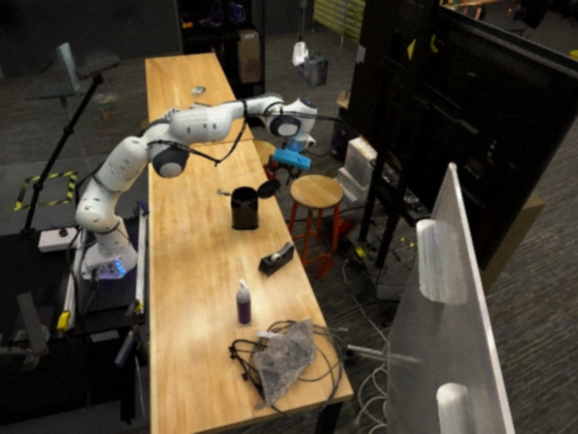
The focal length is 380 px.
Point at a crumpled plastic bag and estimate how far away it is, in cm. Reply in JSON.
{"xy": [297, 357], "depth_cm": 115.3}
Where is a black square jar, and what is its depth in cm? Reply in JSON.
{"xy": [243, 203], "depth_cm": 157.4}
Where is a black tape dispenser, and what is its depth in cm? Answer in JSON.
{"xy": [279, 258], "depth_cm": 148.4}
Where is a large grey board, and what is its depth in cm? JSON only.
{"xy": [430, 375], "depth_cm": 119.2}
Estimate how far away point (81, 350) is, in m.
2.030
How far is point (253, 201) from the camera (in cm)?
158.9
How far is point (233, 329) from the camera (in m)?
1.301
